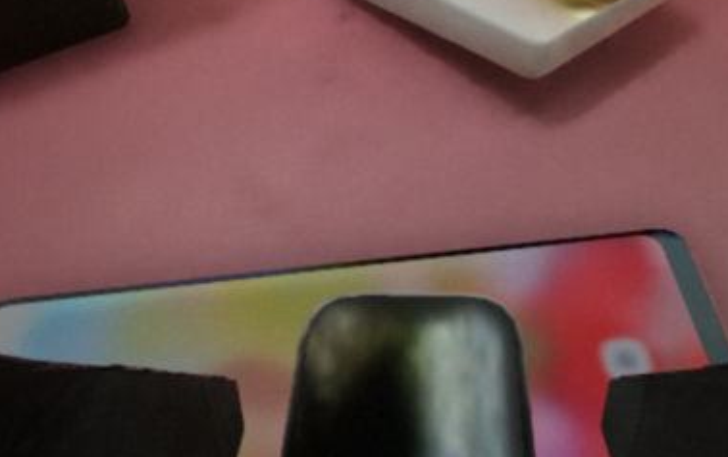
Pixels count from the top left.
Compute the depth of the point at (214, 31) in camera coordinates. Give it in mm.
Looks like 226 mm.

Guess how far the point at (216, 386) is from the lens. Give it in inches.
That's 4.0 in.

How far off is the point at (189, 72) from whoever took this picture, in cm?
It's about 21.3 cm away.

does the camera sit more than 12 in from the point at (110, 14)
No.

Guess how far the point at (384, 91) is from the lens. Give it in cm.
20.1 cm.

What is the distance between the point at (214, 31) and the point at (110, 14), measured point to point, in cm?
That's roughly 3.3 cm.

